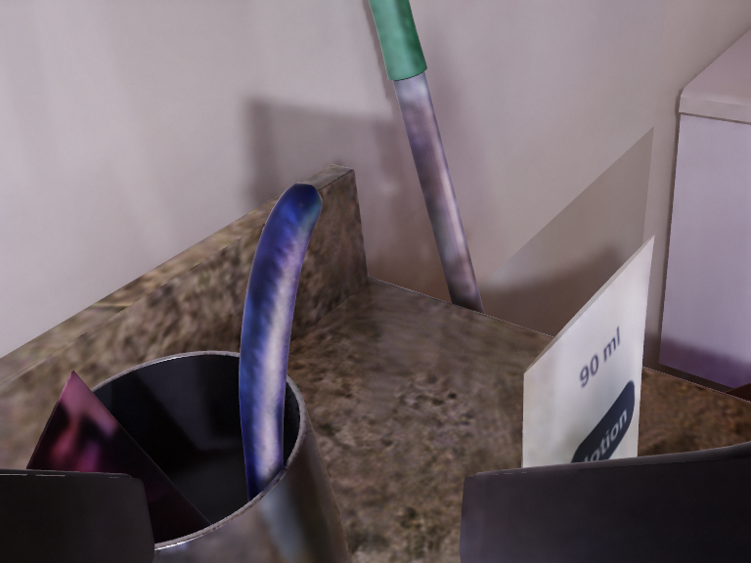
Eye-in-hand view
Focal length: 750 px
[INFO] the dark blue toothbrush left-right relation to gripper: Left
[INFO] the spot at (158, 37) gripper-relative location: Left by 3.4 in, up by 0.4 in, forward by 11.0 in
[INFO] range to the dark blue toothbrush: 6.7 in
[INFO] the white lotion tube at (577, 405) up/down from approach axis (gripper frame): Down by 1.3 in
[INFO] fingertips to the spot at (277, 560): Left by 0.7 in, down by 3.7 in, forward by 3.1 in
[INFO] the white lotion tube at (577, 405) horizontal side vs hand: Right
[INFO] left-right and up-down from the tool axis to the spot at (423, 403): Right by 1.3 in, down by 6.3 in
